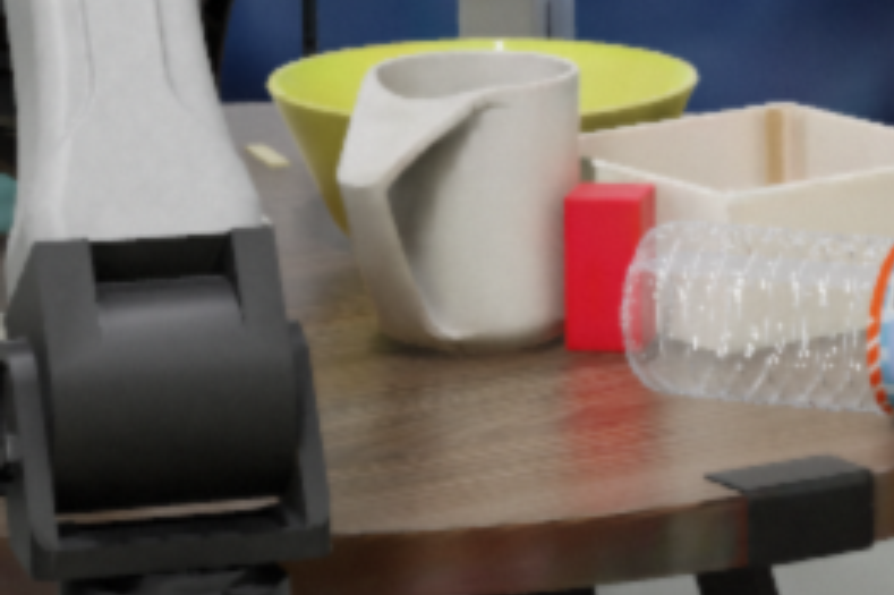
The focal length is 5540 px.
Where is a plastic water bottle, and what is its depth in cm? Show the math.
Position in the image: (851, 355)
Edge pixels: (867, 410), (882, 238)
Size in pixels = sqrt((882 - 867)^2 + (410 - 238)^2) = 173 px
True size: about 6.2 cm
Depth = focal length * true size / size in pixels = 5540 * 6.2 / 173 = 198.5 cm
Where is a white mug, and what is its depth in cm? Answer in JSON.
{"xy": [480, 175], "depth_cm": 206.0}
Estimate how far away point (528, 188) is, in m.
2.068
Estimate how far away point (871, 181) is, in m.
2.104
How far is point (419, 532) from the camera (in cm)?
183.6
